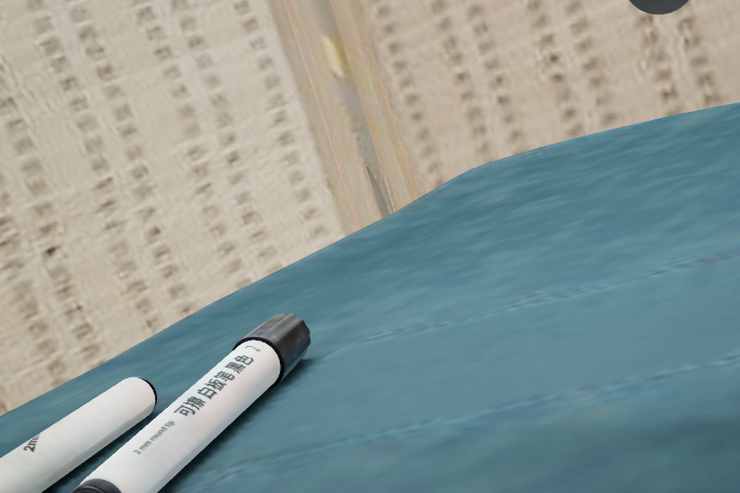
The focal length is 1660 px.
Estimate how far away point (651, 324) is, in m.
0.436
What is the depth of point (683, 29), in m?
0.876
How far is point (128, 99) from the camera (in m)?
0.946
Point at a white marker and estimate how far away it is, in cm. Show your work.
Pixel: (236, 375)
Edge pixels: (163, 410), (199, 452)
Apparent span = sqrt((199 - 163)**2 + (452 - 410)**2) = 55 px
Actual span ~ 1.5 cm
Distance from the camera = focal length * actual span / apparent span = 1660 * 1.5 / 55 = 45.3 cm
